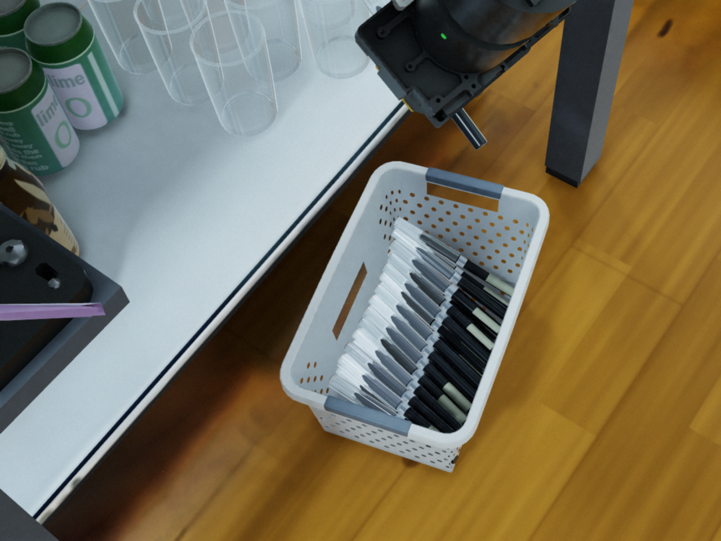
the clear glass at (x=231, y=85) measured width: 0.06 meters
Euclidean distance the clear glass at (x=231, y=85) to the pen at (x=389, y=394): 0.30 meters
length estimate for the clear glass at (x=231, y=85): 0.11 meters
